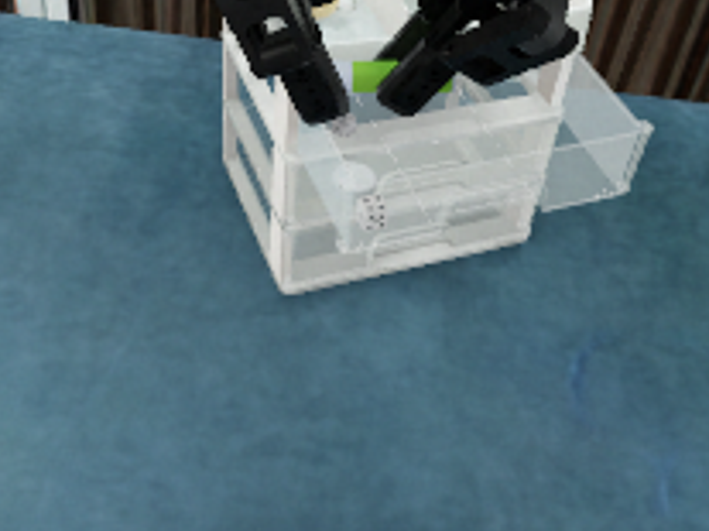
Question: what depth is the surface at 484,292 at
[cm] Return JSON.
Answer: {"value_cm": 79.3}

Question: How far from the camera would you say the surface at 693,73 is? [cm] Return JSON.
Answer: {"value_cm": 110.6}

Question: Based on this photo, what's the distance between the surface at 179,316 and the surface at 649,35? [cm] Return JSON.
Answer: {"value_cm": 63.5}

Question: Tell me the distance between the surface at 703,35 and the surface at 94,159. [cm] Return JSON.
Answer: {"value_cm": 63.5}

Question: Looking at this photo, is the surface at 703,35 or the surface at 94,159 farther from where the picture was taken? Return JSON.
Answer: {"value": "surface at 703,35"}

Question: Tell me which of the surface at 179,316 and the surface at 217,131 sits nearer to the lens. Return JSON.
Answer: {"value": "surface at 179,316"}

